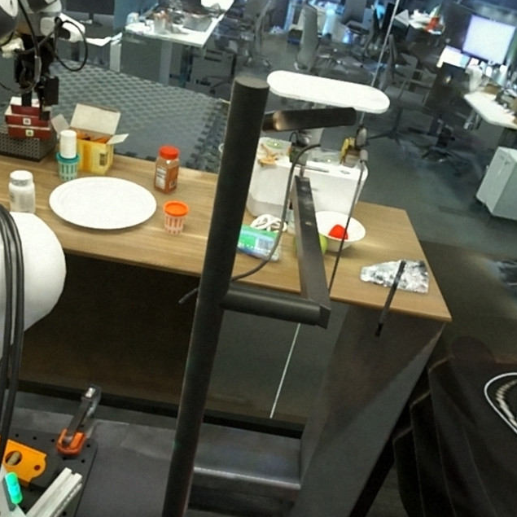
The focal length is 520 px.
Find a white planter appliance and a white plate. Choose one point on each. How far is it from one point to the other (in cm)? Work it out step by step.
White planter appliance: at (296, 81), depth ≈ 112.8 cm
White plate: at (111, 199), depth ≈ 117.1 cm
Offset across the image ≈ 48.3 cm
Depth offset = 117.1 - 112.8 = 4.3 cm
Straight-line distance = √(offset across the image² + depth offset²) = √(48.3² + 4.3²) = 48.5 cm
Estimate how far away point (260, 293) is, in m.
0.496
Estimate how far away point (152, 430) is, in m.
0.807
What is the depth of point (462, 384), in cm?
103.1
